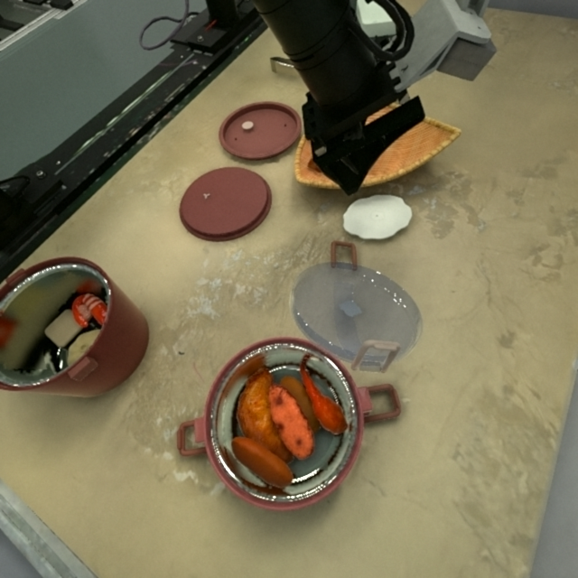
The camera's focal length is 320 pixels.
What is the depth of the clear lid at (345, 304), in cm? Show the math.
True size ~ 14.7 cm
Edge pixels: (305, 269), (404, 357)
Apparent size = sqrt((404 - 305)**2 + (357 - 269)**2) = 132 px
Distance = focal length * true size / apparent size = 320 * 14.7 / 132 = 35.6 cm
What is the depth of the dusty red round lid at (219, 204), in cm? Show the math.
True size ~ 14.0 cm
Edge pixels: (179, 204), (271, 204)
Apparent size = 271 - 179 = 92 px
Distance = focal length * true size / apparent size = 320 * 14.0 / 92 = 48.7 cm
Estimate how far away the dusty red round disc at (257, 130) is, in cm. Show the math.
True size ~ 14.2 cm
Edge pixels: (219, 130), (301, 130)
Apparent size = 301 - 219 = 82 px
Distance = focal length * true size / apparent size = 320 * 14.2 / 82 = 55.4 cm
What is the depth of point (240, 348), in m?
0.388
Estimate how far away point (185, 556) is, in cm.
30.0
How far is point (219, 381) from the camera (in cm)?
31.6
